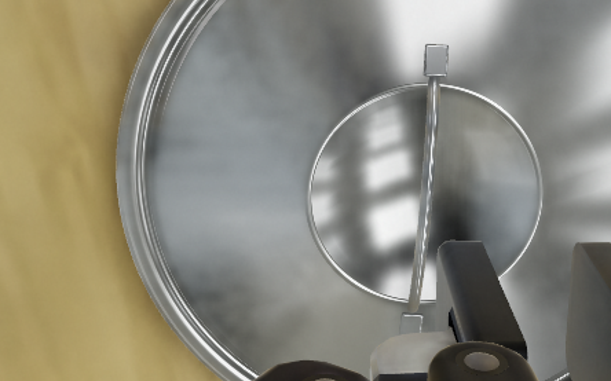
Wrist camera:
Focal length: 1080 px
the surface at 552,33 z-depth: 201 mm
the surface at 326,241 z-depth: 211 mm
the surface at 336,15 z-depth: 200 mm
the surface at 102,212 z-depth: 224 mm
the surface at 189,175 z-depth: 213 mm
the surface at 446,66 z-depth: 198 mm
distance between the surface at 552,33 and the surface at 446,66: 22 mm
